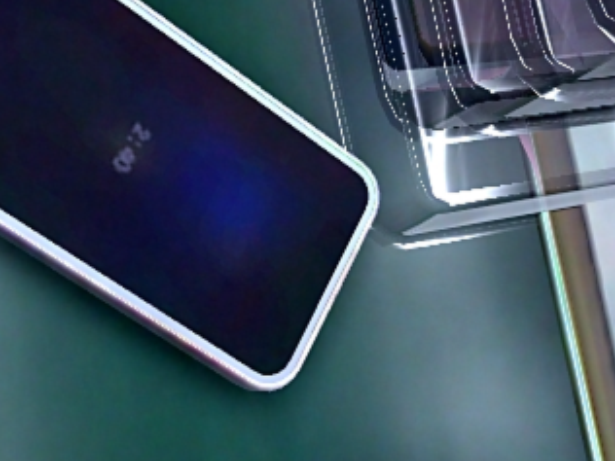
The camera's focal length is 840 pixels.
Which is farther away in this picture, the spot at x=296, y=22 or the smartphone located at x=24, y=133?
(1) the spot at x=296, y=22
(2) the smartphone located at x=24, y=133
1
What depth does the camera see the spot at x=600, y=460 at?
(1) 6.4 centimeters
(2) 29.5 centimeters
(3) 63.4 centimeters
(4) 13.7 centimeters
2
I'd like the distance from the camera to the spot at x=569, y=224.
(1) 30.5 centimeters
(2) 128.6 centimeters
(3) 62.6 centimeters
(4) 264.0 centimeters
1
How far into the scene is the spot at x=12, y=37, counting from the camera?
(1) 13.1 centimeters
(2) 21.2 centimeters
2
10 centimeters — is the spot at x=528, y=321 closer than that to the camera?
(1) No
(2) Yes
1
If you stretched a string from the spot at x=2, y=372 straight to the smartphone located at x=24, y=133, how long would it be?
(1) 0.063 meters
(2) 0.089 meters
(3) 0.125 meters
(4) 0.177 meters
1
